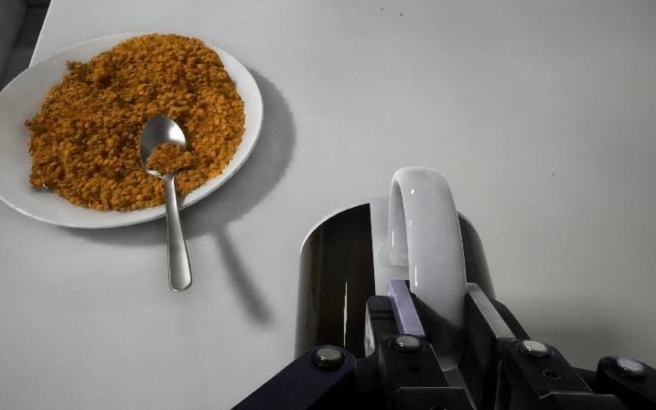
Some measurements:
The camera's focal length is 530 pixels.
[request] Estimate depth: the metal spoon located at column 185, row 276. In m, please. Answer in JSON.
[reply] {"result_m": 0.266}
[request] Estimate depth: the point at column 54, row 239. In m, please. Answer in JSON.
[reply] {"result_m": 0.318}
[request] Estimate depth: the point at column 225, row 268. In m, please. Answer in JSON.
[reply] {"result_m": 0.310}
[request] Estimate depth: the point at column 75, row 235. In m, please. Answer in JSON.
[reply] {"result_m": 0.320}
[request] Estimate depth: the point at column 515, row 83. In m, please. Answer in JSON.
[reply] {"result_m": 0.423}
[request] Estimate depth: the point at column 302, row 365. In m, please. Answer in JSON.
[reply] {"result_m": 0.110}
